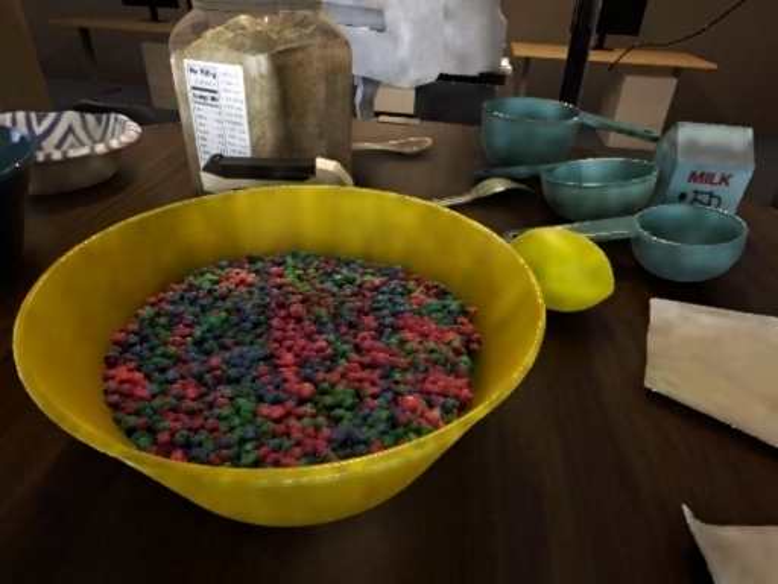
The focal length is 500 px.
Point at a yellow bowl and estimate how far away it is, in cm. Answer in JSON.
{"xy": [401, 227], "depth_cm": 24.9}
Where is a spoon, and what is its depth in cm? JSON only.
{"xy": [407, 145], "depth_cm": 53.0}
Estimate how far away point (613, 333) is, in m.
0.270
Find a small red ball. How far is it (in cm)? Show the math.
Position in the image: (371, 387)
Edges: (345, 395), (391, 388)
Apparent size = sqrt((391 - 345)**2 + (395 - 388)**2) = 47 px
True size ~ 1.7 cm
Distance = focal length * true size / apparent size = 500 * 1.7 / 47 = 18.1 cm
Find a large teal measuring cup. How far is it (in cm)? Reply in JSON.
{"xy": [535, 126], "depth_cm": 43.5}
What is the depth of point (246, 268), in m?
0.242
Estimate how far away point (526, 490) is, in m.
0.186
